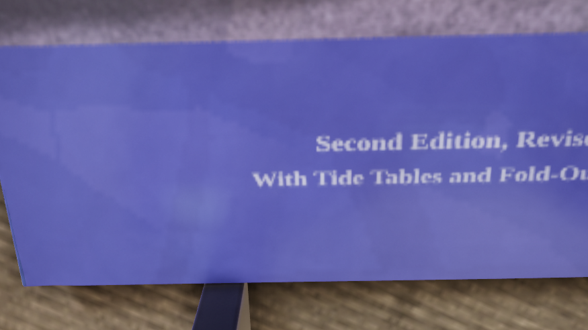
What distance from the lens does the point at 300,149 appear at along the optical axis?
0.131m

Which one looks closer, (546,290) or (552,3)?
(552,3)

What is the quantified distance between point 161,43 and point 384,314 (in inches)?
2.80

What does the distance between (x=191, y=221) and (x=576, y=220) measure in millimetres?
65

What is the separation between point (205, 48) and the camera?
12.4 cm

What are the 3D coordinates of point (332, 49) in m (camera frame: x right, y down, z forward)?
(0.006, -0.018, 0.123)

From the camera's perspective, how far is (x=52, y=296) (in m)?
0.163

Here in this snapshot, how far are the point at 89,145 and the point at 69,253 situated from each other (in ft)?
0.073

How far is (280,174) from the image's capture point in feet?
0.439

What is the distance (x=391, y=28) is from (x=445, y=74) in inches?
0.45

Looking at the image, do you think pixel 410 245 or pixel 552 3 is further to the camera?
pixel 410 245

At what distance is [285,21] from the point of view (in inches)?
4.78

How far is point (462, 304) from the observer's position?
0.517 feet

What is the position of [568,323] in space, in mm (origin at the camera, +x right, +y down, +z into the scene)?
(54, 31, 159)

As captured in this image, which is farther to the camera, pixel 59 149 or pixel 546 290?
pixel 546 290

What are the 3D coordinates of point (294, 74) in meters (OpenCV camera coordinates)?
(0.000, -0.014, 0.125)

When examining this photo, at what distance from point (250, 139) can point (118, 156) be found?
0.022m

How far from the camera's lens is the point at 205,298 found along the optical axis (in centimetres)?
14.0

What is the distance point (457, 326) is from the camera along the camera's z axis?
16.1 cm

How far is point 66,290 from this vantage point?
16.2 cm

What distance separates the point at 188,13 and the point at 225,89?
13 mm
